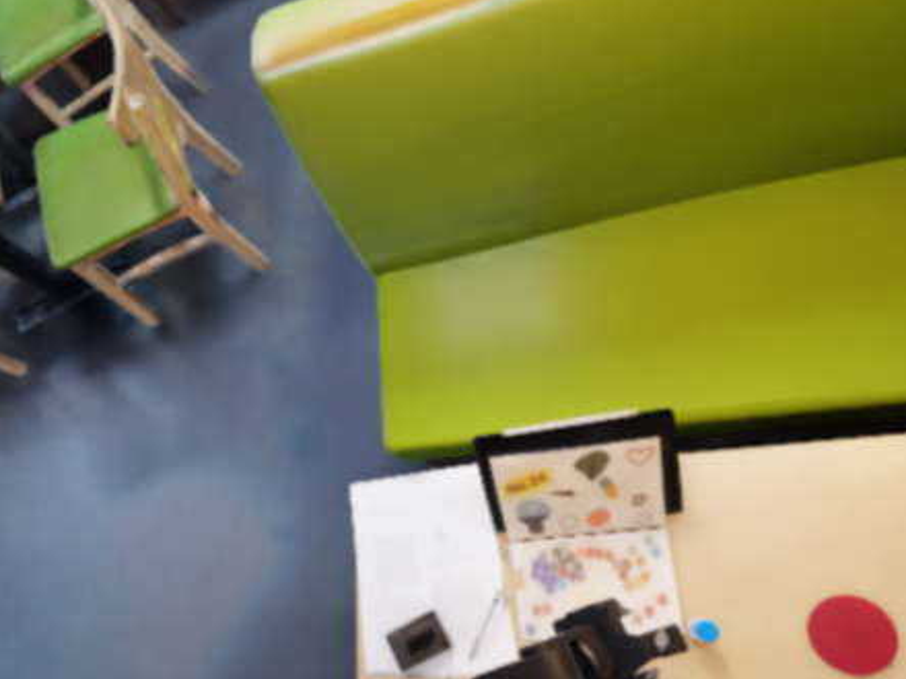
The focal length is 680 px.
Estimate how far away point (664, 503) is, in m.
0.885
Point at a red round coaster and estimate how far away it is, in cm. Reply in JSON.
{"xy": [859, 630], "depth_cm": 80.3}
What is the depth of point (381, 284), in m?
1.459
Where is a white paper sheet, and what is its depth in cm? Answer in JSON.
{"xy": [416, 535], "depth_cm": 99.7}
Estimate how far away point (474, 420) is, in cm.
131.6
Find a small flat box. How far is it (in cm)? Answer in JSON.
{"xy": [408, 651], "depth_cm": 93.9}
